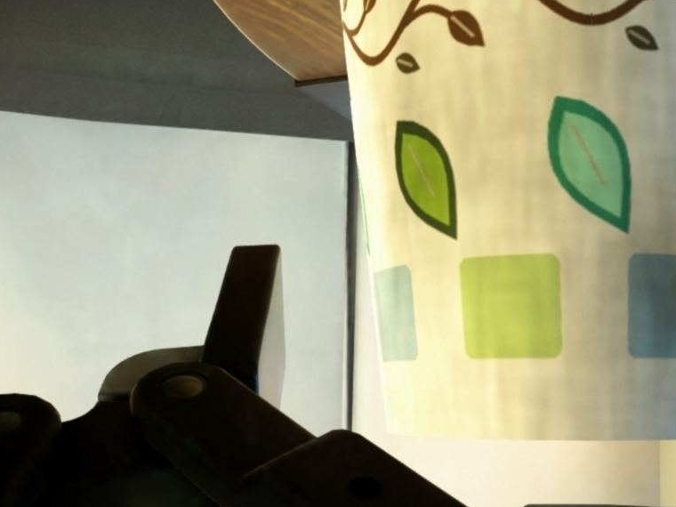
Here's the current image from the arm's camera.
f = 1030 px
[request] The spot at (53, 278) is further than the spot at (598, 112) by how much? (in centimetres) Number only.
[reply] 143.0
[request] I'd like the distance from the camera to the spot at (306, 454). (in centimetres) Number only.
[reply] 9.4
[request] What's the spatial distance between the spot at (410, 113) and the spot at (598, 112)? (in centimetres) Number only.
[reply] 2.9
